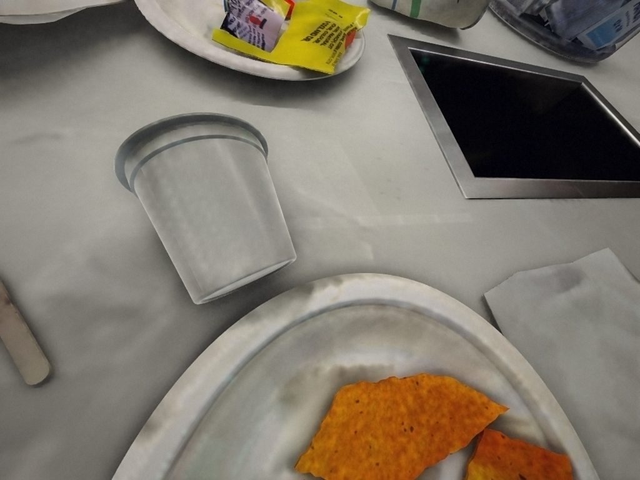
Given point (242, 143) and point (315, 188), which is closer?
point (242, 143)

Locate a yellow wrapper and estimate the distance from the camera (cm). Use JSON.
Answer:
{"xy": [310, 26], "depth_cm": 14.3}

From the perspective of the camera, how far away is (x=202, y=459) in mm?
59

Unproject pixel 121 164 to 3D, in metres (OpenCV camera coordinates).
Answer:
(-0.056, -0.021, 0.062)

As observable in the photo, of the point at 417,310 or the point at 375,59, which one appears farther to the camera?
the point at 375,59

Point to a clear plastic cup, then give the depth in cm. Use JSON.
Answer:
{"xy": [222, 179], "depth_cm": 6.0}

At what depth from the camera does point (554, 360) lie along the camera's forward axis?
0.339 feet

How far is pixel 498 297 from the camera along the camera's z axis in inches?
4.36

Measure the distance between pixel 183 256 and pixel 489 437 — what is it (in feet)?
0.398

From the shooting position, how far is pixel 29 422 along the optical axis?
0.203ft

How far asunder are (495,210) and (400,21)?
23.2 centimetres

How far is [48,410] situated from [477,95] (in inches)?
16.06

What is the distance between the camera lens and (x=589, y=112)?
0.268 meters

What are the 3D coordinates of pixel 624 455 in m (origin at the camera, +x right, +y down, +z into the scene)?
(0.125, 0.089, 0.089)

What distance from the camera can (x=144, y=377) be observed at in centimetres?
7.1

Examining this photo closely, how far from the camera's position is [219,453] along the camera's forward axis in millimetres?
62

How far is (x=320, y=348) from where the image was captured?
0.263 ft

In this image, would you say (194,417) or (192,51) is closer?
(194,417)

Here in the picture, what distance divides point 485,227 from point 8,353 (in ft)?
0.698
